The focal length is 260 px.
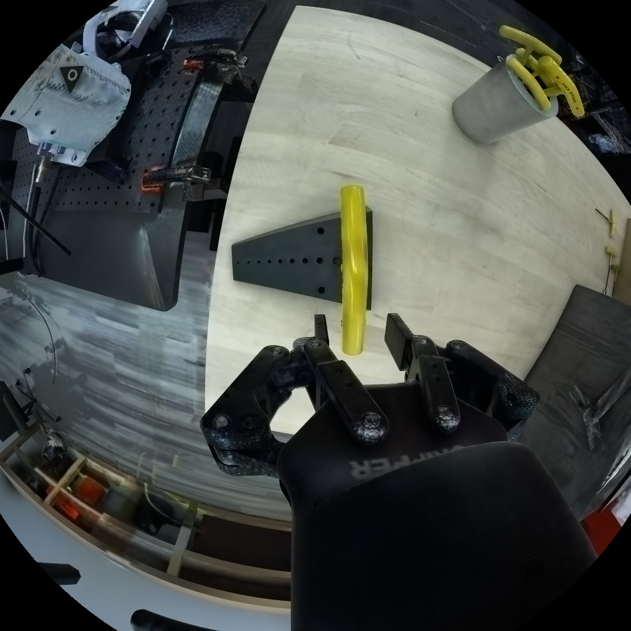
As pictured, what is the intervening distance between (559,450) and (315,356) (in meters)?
0.490

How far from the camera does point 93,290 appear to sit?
0.326 metres

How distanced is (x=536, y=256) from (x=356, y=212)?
442 millimetres

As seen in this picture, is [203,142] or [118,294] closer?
[203,142]

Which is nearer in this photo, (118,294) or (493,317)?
(118,294)

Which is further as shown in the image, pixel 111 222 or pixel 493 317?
pixel 493 317

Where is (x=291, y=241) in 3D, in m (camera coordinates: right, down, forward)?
(-0.032, -0.096, 0.324)

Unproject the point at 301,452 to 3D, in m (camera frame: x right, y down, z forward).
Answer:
(-0.004, 0.041, 0.069)

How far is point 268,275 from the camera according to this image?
0.341 metres

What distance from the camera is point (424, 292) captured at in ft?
1.223

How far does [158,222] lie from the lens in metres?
0.306

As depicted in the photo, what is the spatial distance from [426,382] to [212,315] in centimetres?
35.3

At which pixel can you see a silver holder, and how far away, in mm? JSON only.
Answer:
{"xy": [497, 104], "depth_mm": 194}

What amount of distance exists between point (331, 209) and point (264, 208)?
0.094m

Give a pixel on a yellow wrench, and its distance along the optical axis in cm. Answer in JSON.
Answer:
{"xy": [355, 208], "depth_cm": 16.6}

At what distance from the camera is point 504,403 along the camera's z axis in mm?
79

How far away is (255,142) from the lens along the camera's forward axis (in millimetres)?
307

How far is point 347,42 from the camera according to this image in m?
0.252

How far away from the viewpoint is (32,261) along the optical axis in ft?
0.894
